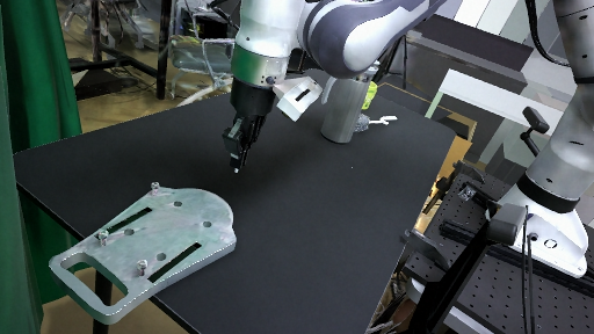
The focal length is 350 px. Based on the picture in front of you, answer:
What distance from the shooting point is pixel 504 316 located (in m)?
0.65

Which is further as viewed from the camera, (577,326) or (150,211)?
(577,326)

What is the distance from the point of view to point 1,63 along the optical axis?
624 millimetres

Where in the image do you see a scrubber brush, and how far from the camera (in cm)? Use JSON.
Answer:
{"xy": [361, 120], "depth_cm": 111.9}

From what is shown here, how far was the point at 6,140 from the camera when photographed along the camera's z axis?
1.456 ft

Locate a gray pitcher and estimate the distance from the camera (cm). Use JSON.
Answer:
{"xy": [341, 121], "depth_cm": 99.3}

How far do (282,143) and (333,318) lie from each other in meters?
0.52

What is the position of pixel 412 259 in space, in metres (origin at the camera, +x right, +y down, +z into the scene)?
(0.234, 0.187, 0.703)

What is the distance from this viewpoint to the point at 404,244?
0.73 meters

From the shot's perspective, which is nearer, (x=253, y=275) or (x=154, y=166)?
(x=253, y=275)

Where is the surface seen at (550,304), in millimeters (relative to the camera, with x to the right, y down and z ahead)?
(515, 279, 705)

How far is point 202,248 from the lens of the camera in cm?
55.4

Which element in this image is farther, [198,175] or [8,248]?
[198,175]

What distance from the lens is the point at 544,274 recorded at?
766 mm

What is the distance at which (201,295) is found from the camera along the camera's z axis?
20.10 inches

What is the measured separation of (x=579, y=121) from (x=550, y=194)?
0.16 meters

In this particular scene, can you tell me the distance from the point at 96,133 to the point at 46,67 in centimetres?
20.6

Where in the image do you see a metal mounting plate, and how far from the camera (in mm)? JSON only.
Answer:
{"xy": [140, 230], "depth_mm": 551}

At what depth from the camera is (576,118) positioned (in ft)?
2.33

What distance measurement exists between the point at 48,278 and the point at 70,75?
25.11 inches
